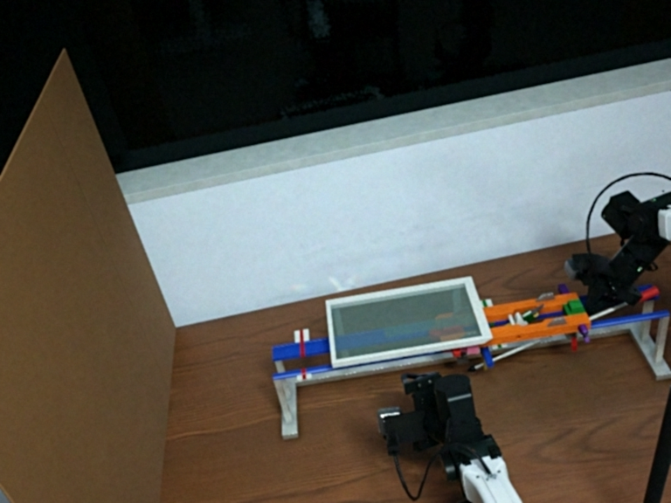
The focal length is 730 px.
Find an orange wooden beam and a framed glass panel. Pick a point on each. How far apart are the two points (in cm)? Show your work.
Orange wooden beam: pixel (513, 332), depth ≈ 136.6 cm
Framed glass panel: pixel (404, 328), depth ≈ 137.8 cm
Offset in the image plane ≈ 20.4 cm
Depth offset = 137.8 - 136.6 = 1.2 cm
Straight-line distance = √(offset in the image plane² + depth offset²) = √(20.4² + 1.2²) = 20.4 cm
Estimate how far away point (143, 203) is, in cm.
156.4
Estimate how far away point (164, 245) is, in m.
1.636
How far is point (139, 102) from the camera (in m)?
1.531
